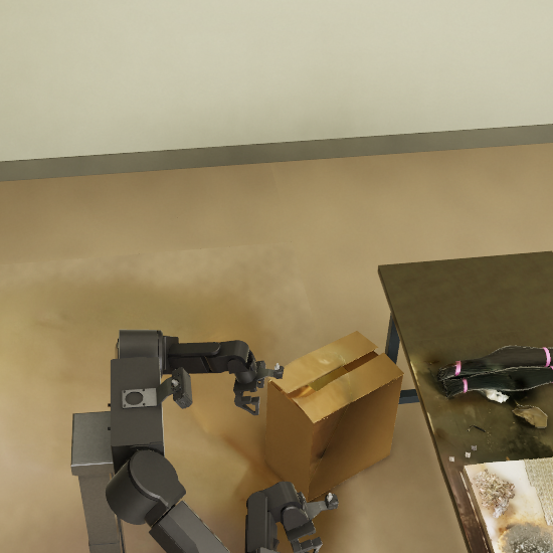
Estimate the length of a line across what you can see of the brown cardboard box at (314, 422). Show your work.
True size ≈ 61.2 cm
Opposite edges: (265, 451), (403, 372)
Size in pixels = √((403 - 265)² + (451 - 372)²) = 159 px
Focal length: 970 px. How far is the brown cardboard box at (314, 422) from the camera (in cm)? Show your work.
Distance from the camera = focal length × true size / size in pixels = 970 × 61.2 / 159 = 373.4 cm
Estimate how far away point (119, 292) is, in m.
4.461
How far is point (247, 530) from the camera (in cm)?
210.9
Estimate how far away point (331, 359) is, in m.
3.485
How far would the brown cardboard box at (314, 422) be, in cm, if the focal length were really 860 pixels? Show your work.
Distance from the camera = focal length × true size / size in pixels = 860 × 61.2 / 159 = 331.0 cm
